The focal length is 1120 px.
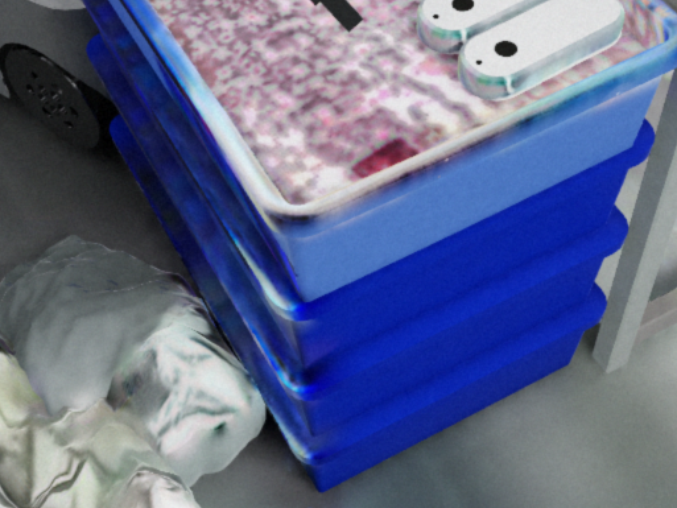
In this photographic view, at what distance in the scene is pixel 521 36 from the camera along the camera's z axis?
1.015 metres

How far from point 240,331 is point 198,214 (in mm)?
171

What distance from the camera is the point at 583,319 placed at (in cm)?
137.9

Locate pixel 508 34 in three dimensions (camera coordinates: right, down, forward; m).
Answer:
(0.154, -0.199, 1.017)

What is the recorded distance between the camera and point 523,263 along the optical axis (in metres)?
1.234

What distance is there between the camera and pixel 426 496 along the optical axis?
141.0 centimetres

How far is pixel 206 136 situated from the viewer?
3.605 ft

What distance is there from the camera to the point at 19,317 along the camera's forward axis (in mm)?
1408

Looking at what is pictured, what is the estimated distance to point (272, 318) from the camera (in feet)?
3.962

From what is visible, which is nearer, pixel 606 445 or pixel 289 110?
pixel 289 110

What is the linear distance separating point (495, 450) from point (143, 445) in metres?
0.463

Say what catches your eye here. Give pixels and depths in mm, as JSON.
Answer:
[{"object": "casing", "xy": [573, 20], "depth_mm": 1025}, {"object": "stacked blue crates", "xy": [462, 308], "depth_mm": 1210}]

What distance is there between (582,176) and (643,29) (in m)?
0.154

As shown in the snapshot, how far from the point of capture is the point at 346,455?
4.434 ft

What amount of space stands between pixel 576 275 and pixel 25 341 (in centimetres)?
66.5

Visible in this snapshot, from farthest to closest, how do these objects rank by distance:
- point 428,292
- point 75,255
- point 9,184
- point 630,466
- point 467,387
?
point 9,184
point 75,255
point 630,466
point 467,387
point 428,292

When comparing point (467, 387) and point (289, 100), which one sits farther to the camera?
point (467, 387)

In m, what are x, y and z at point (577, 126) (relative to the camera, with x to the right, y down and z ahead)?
(0.220, -0.118, 1.034)
